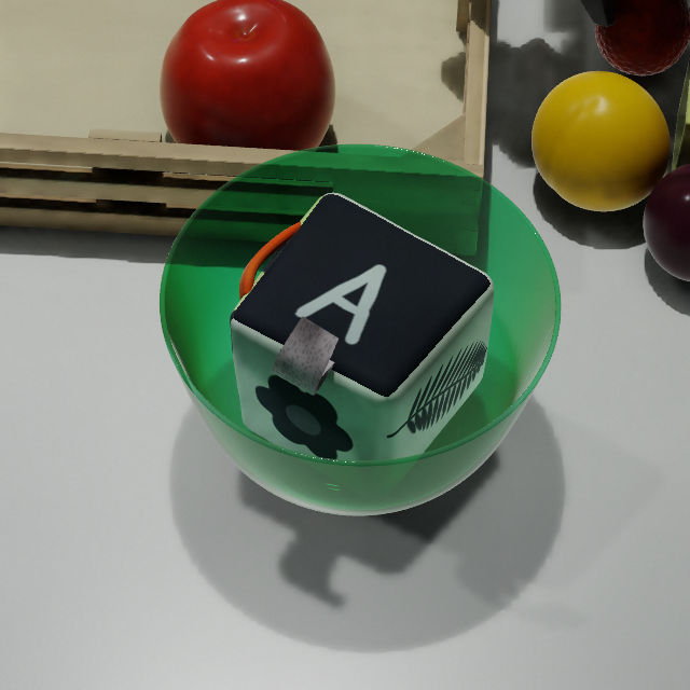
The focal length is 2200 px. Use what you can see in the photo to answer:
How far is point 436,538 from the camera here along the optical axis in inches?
34.52

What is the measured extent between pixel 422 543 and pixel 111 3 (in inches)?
12.66

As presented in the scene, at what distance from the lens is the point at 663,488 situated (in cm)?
89.2

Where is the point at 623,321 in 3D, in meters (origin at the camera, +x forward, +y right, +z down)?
(0.940, 0.119, -0.010)

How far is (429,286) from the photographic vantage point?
0.839 metres

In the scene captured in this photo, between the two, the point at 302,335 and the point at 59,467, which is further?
the point at 59,467

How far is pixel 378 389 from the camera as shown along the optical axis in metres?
0.817

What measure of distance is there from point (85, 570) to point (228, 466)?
73 millimetres

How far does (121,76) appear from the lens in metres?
1.011

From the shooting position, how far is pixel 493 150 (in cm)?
99.4

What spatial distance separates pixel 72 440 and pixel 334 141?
0.625 feet

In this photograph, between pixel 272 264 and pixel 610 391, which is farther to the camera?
pixel 610 391

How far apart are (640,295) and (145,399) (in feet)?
0.714

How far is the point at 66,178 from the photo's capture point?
93.8 centimetres

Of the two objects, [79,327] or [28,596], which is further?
[79,327]

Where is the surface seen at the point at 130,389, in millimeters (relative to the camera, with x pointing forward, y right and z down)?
(916, -89, 19)

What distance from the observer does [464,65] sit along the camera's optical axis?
3.340 feet
